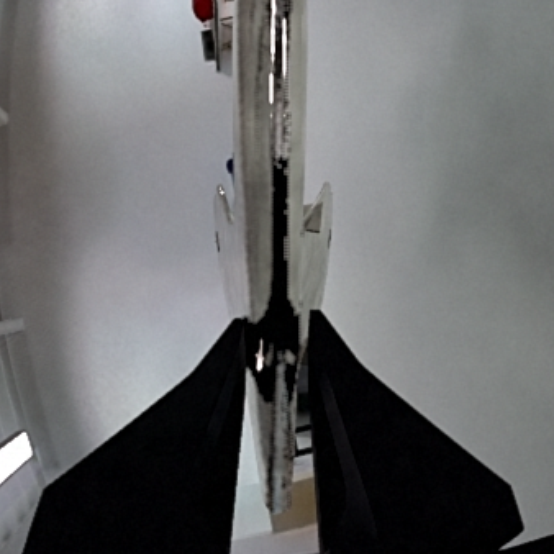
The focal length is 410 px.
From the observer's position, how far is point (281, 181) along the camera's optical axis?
0.222ft

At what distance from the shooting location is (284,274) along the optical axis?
3.09 inches

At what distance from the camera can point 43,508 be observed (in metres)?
0.041

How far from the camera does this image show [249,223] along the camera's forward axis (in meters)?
0.078

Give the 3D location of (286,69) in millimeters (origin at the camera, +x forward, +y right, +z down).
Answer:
(57, 1, -32)

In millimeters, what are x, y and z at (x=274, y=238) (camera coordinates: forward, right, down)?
(74, 0, -7)

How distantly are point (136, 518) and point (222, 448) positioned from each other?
0.182ft

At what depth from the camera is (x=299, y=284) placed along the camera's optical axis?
8.4 centimetres

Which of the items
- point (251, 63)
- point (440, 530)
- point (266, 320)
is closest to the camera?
point (440, 530)

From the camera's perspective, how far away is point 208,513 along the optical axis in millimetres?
87

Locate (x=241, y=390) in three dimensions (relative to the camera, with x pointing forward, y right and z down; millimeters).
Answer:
(105, -9, 30)

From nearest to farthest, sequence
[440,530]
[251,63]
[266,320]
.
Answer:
1. [440,530]
2. [251,63]
3. [266,320]

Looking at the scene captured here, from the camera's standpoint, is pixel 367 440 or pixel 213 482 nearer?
pixel 367 440

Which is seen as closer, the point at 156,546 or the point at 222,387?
the point at 156,546

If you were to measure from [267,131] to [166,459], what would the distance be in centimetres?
5.3

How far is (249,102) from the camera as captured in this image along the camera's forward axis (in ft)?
0.207

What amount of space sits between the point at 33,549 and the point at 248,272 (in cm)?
6.6

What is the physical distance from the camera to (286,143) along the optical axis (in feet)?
0.209

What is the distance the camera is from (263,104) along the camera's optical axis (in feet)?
0.200

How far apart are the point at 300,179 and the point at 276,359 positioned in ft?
0.141

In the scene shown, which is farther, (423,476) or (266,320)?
(266,320)
